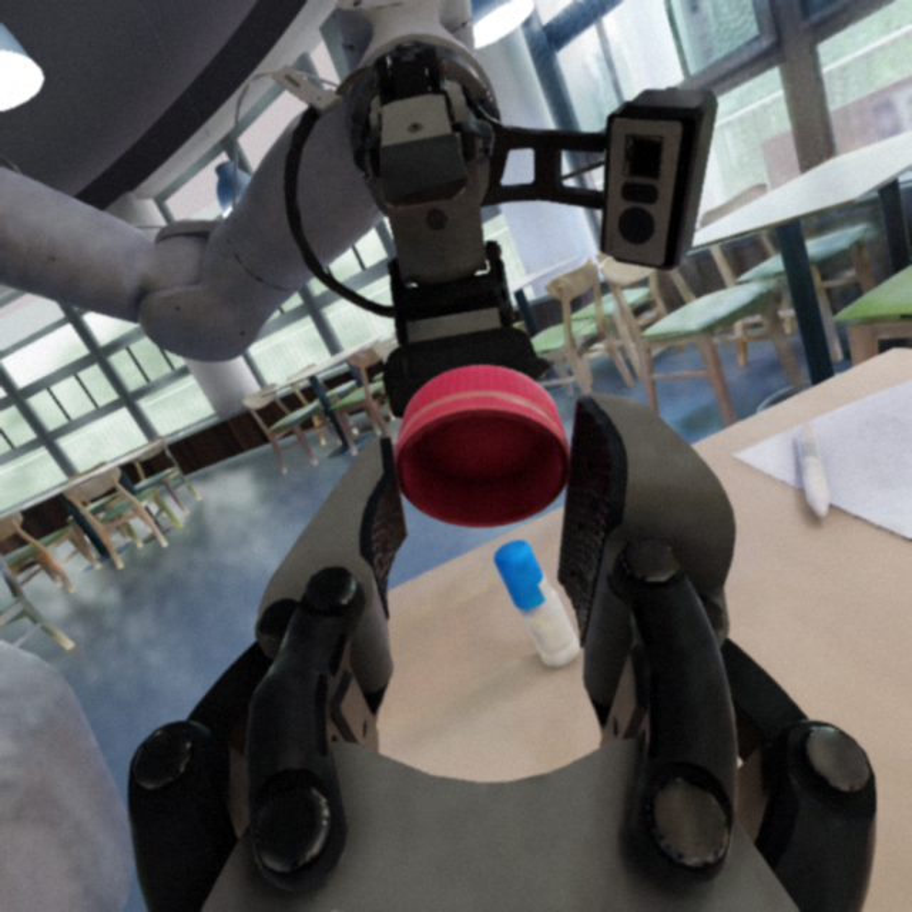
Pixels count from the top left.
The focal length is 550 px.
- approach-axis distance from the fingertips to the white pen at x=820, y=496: 0.14 m
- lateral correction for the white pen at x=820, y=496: Right
